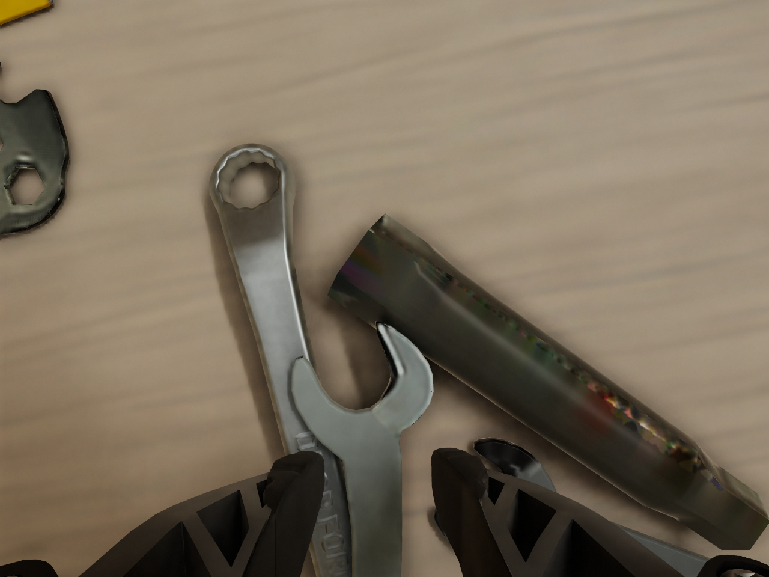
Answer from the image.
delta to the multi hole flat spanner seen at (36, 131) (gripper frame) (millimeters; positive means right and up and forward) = (-94, 79, 44)
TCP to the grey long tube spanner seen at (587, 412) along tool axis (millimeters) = 15
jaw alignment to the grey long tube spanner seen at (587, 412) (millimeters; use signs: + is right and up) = (49, 11)
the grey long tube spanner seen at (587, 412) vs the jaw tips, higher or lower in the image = higher
